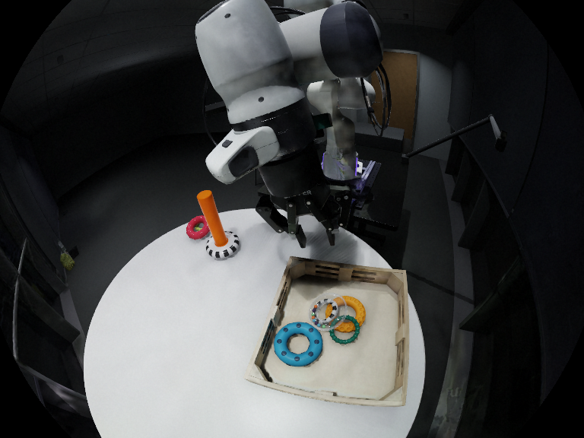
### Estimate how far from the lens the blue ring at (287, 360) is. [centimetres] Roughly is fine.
The depth is 34 centimeters.

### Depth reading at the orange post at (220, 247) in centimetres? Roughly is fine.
The depth is 59 centimeters.

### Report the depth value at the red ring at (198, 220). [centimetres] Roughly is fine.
69 centimeters or so.

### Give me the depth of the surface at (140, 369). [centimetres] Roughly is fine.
Looks like 32 centimeters.

